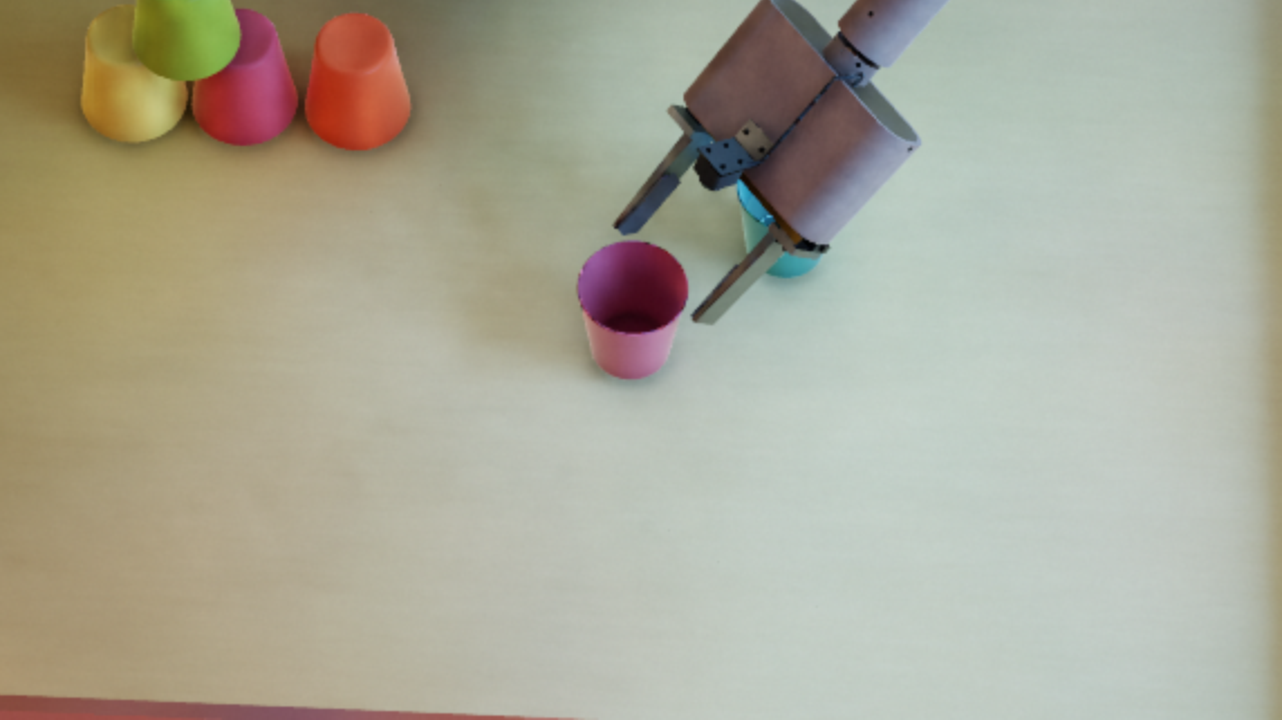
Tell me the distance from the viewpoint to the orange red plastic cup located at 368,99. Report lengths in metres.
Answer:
Depth: 2.89 meters.
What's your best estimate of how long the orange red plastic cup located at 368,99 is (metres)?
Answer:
It's about 0.10 meters long.
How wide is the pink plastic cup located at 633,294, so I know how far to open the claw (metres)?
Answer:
Best guess: 0.07 meters.
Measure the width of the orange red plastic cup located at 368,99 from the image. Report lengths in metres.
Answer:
Close to 0.07 meters.
